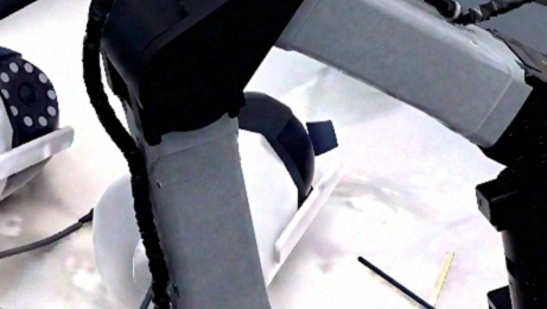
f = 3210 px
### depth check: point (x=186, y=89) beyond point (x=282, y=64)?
nope

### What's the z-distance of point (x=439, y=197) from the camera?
Around 8.0 feet.

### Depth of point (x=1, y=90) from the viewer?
It's roughly 7.8 feet from the lens.

